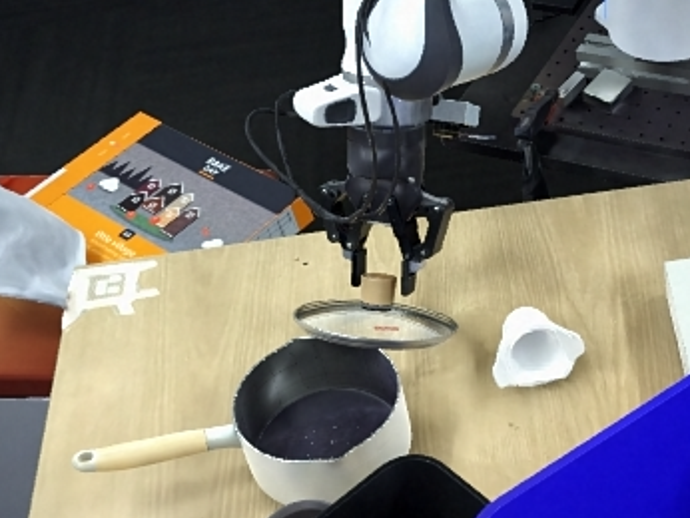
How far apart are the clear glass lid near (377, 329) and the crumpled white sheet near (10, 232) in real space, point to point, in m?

about 0.60 meters

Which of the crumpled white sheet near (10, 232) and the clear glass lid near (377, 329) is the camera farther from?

the crumpled white sheet

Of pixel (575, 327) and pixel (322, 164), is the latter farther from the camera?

yes

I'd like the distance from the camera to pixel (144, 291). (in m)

about 1.77 meters

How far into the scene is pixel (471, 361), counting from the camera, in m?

about 1.60 meters

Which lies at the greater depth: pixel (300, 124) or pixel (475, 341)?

pixel (300, 124)

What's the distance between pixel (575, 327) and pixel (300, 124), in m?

about 1.65 meters

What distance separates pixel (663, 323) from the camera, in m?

about 1.59 meters

